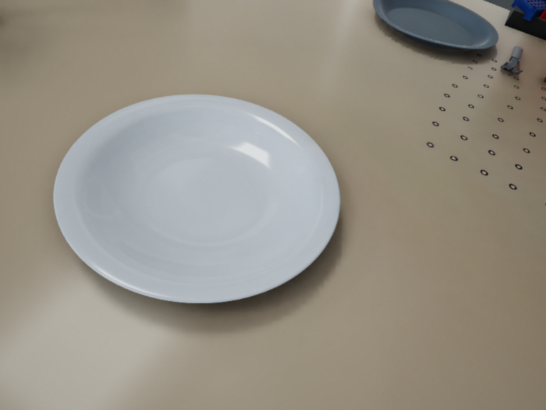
Input: Which object has the greater depth, the surface at (215, 225) or the grey plate at (466, 31)?
Output: The grey plate at (466, 31)
Input: Which object has the greater depth, the white plate at (126, 184) or the surface at (446, 39)?
Output: The surface at (446, 39)
Input: Which object has the greater depth, the surface at (212, 244) or the surface at (229, 157)?
Output: The surface at (229, 157)
